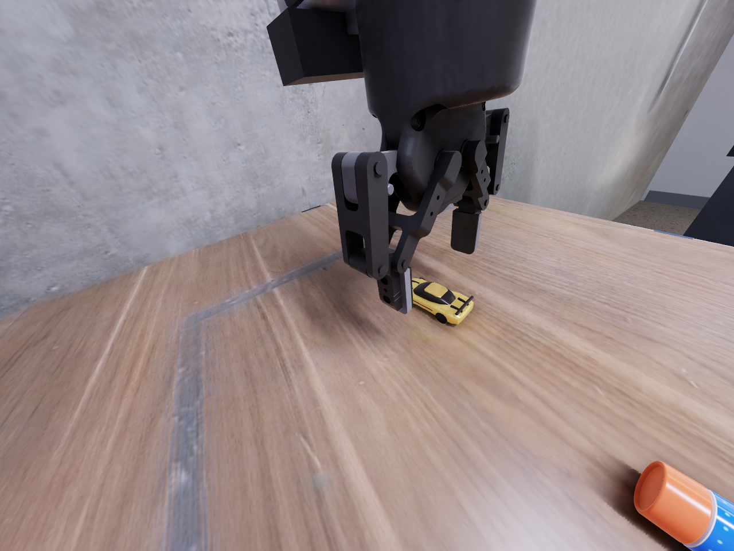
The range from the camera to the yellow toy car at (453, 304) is 19.7 cm.
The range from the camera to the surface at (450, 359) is 17.4 cm.
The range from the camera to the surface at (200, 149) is 37.1 cm.
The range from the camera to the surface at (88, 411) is 18.5 cm.
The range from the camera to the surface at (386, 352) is 18.7 cm.
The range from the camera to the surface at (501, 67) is 8.9 cm.
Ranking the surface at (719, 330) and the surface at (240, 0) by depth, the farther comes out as the surface at (240, 0).
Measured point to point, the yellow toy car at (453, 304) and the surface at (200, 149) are 44.7 cm apart.
